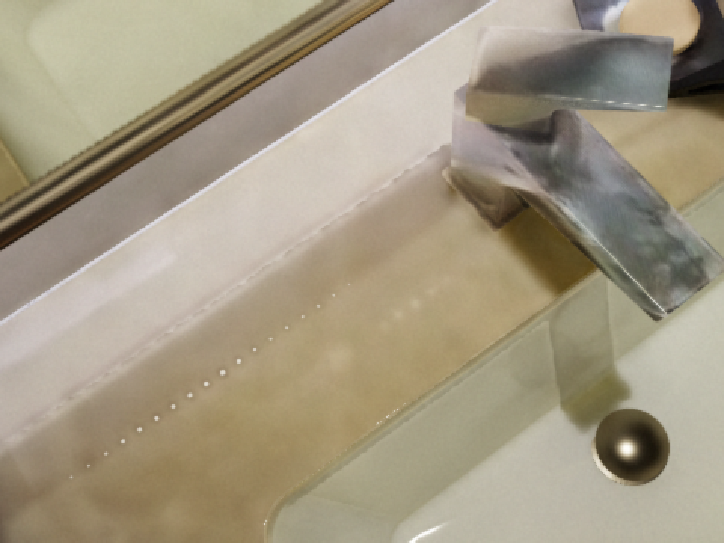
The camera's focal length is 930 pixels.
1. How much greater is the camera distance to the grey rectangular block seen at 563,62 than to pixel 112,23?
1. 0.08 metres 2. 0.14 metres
2
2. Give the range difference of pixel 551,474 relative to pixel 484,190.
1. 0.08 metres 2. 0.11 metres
2
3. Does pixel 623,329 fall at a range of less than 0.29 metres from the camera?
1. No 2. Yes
1
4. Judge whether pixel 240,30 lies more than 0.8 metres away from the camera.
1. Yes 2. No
2
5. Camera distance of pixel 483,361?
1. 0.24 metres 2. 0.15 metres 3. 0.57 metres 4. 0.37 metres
3
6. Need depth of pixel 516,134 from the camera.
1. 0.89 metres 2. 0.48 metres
2
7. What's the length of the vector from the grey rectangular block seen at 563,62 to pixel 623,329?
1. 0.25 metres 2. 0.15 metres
1
